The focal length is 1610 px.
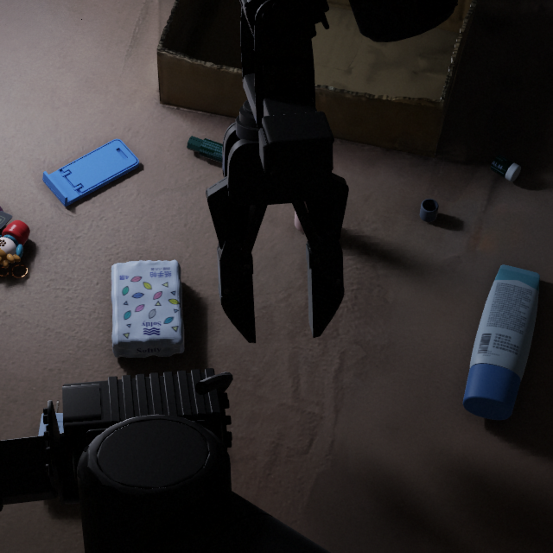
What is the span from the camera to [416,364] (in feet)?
4.31

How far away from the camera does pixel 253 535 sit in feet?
2.45

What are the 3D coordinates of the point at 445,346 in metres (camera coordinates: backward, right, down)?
(-1.324, 0.139, 0.058)

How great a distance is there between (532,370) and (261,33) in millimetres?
392

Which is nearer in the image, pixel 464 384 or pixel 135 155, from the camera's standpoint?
pixel 464 384

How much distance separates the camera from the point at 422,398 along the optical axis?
50.96 inches

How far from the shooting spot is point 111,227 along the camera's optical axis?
1.39 m

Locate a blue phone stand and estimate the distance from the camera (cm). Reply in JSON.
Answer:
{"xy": [70, 183], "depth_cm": 140.6}

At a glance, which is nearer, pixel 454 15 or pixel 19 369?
pixel 19 369

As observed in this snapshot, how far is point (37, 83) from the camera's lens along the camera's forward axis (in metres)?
1.48

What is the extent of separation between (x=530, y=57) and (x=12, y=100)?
484mm

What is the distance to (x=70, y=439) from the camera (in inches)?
33.55

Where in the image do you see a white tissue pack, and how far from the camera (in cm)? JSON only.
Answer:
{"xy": [135, 289], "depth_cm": 131.6}

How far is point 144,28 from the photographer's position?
1524mm

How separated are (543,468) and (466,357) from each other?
0.12 metres

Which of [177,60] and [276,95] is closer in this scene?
[276,95]

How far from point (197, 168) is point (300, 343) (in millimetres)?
204

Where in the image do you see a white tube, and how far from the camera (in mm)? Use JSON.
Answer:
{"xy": [502, 325], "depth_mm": 1307}

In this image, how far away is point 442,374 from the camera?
51.51 inches

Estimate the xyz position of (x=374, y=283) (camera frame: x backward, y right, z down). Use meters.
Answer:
(-1.359, 0.083, 0.006)
